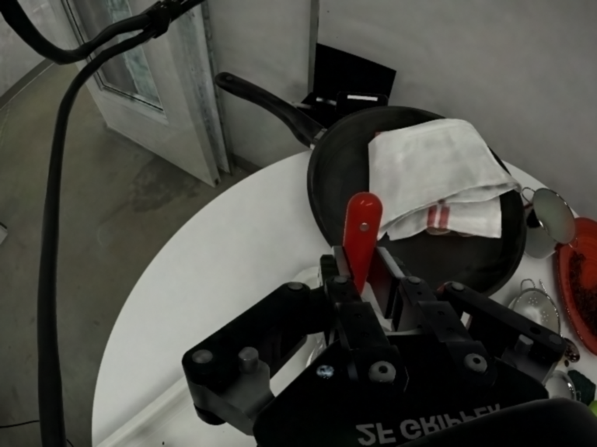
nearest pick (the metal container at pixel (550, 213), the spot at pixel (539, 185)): metal container at pixel (550, 213)
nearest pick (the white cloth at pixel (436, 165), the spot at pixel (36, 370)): white cloth at pixel (436, 165)
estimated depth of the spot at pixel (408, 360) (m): 0.079
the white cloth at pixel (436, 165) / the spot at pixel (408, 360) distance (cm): 32.4
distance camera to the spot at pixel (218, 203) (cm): 41.2
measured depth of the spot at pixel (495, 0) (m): 0.341
